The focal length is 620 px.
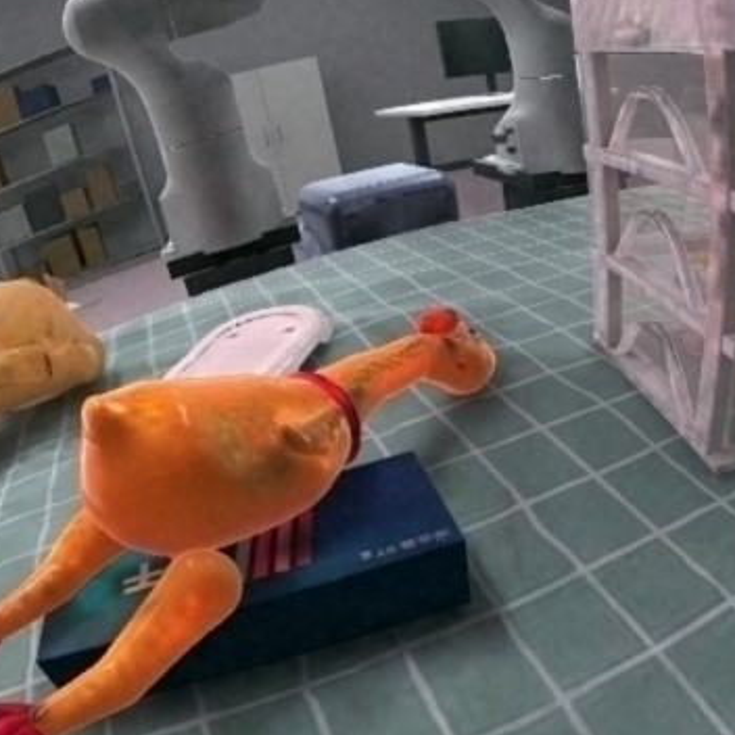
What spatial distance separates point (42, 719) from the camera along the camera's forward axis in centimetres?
14.3

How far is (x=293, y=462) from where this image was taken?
21.4cm

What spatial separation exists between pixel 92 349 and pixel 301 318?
16.9cm

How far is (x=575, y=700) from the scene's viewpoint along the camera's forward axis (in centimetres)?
17.4

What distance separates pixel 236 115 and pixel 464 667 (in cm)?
70.6

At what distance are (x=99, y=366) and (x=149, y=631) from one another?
1.142ft

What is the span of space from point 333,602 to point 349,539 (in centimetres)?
2.4

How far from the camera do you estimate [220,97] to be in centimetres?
70.0

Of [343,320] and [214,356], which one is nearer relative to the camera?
[214,356]

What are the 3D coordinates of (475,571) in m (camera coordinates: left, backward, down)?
(-0.044, -0.237, 0.080)

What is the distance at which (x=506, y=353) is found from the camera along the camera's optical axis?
39.4cm

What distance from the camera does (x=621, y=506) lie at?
252 mm

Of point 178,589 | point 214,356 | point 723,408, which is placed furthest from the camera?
point 214,356

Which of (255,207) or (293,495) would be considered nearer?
(293,495)

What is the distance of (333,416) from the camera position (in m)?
0.242

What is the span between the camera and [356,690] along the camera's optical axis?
193 millimetres

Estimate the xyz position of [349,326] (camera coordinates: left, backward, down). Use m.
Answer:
(0.013, -0.476, -0.031)
